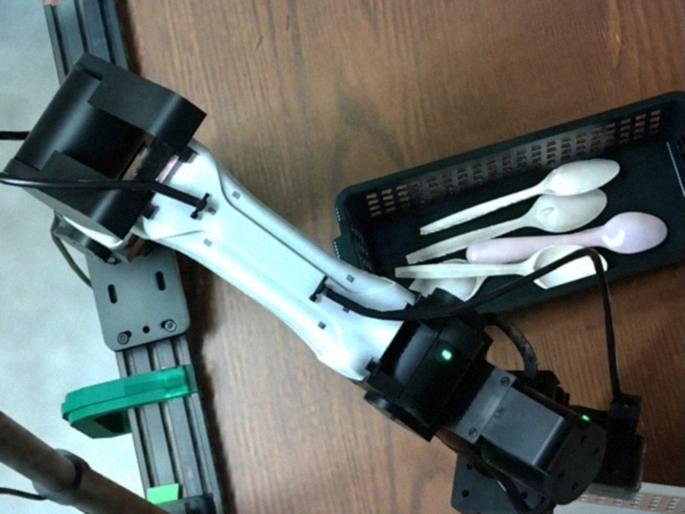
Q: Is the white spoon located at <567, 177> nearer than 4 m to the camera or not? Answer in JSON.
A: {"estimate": true}
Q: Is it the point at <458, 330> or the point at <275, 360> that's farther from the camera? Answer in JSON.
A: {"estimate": "point at <275, 360>"}
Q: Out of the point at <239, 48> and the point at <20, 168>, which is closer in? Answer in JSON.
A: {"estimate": "point at <20, 168>"}
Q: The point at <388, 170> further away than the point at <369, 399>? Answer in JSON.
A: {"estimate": true}
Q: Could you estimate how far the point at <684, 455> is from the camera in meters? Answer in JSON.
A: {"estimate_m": 1.57}
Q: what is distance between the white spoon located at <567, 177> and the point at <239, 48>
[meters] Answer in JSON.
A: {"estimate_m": 0.30}
